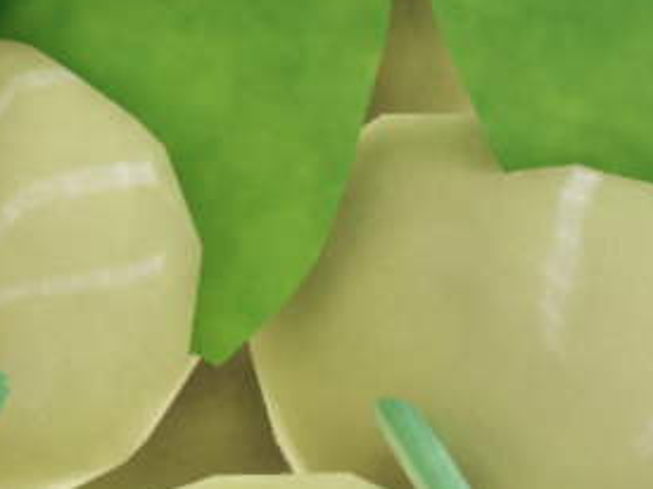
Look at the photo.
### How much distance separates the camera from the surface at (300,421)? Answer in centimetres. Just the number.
6.6

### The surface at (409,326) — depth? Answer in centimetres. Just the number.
6.2

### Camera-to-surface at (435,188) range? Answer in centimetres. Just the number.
6.5

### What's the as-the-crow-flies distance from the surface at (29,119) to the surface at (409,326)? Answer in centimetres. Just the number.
1.5

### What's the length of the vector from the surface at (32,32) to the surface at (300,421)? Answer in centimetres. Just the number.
1.7

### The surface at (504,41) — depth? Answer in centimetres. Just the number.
6.5

